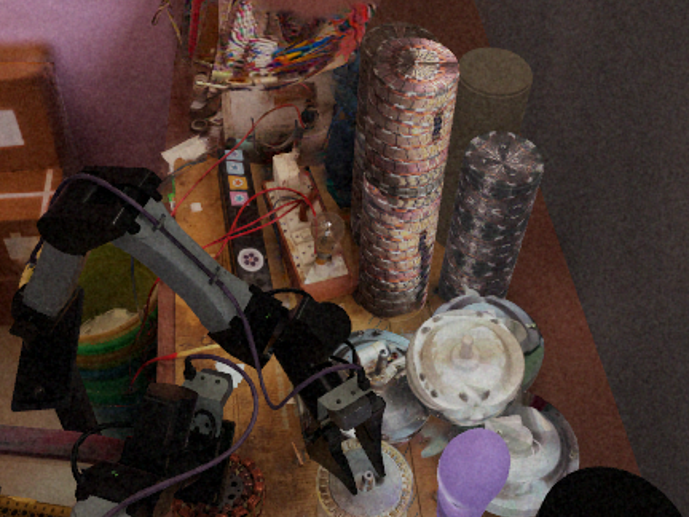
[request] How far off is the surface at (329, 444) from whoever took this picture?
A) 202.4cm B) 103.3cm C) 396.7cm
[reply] B)
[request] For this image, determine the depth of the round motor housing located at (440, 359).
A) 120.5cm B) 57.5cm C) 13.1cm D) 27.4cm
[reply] A)
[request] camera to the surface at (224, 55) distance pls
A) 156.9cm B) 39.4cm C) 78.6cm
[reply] A)
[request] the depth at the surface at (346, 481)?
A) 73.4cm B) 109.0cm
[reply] B)
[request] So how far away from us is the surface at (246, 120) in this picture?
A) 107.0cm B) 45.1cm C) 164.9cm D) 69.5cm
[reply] C)
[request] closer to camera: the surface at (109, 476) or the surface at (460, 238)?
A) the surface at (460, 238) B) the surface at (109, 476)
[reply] B)
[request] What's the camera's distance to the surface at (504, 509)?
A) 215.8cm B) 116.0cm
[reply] B)
